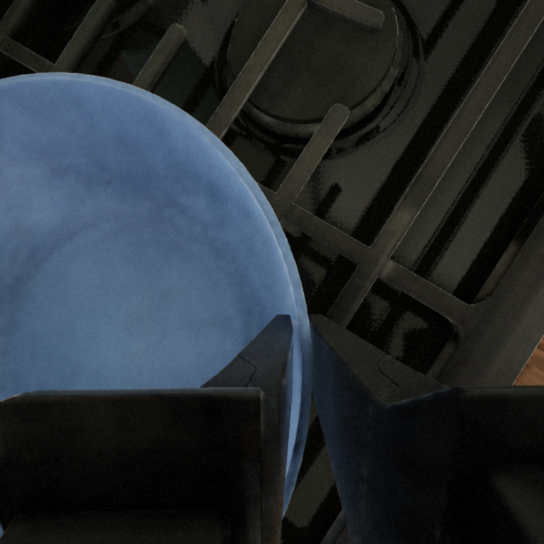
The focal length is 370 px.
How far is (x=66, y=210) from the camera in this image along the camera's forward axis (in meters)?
0.166

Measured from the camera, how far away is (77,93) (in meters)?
0.116

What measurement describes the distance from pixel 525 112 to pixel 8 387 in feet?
0.942

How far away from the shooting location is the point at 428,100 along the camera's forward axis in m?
0.233

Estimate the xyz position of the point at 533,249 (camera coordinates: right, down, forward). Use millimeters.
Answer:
(110, -9, 158)

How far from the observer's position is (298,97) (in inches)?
8.67

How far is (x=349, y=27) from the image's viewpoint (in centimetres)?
22.0

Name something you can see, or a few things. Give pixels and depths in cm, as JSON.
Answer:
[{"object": "stove grate", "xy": [504, 336], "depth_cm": 15.6}]

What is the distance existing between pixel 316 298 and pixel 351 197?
0.067 metres

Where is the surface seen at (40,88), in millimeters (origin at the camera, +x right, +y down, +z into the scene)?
(-72, -57, 116)

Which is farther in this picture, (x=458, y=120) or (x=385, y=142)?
(x=385, y=142)

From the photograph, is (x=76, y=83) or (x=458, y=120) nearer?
(x=76, y=83)

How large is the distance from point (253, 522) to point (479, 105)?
18.9 cm

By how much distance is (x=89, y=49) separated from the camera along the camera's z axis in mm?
218

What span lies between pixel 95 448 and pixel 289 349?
0.158 ft

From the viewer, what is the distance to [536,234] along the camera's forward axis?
0.158 metres

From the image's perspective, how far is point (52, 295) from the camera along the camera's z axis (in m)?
0.172

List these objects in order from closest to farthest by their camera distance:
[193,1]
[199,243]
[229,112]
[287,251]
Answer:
[287,251]
[199,243]
[229,112]
[193,1]
